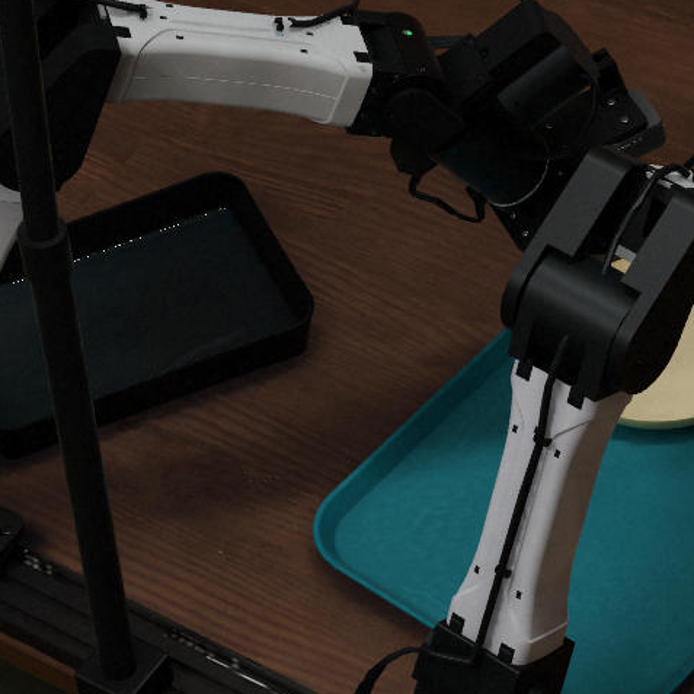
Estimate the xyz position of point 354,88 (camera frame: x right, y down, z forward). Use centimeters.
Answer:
(0.5, -16.9, 217.2)

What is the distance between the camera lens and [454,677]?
6.850ft

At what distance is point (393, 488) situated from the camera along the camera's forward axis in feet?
7.90

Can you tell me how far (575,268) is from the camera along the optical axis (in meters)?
1.98

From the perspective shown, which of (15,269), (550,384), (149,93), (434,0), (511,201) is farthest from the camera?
(434,0)

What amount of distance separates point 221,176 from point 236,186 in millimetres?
14

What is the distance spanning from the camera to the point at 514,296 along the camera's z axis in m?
1.98

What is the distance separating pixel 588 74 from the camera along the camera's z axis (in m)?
2.22

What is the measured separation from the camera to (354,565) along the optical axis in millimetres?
2363

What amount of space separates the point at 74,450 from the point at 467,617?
267 mm

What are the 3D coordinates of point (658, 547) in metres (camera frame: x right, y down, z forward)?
(0.220, 0.142, 2.353)

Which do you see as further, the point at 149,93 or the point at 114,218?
the point at 114,218

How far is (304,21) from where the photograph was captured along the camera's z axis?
217.2 centimetres

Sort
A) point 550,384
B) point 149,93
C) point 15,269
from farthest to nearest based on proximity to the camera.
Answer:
point 15,269, point 149,93, point 550,384

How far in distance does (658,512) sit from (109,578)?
0.43 metres

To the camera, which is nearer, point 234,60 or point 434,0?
point 234,60

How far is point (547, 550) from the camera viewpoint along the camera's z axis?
2036 millimetres

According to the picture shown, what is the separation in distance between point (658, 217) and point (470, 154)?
0.913 feet

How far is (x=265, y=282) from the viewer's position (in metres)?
2.55

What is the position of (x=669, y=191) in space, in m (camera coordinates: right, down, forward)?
(0.193, -0.093, 1.989)

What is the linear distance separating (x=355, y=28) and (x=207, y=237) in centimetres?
42.9

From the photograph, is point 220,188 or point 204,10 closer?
point 204,10

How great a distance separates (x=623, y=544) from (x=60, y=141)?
1.710 ft
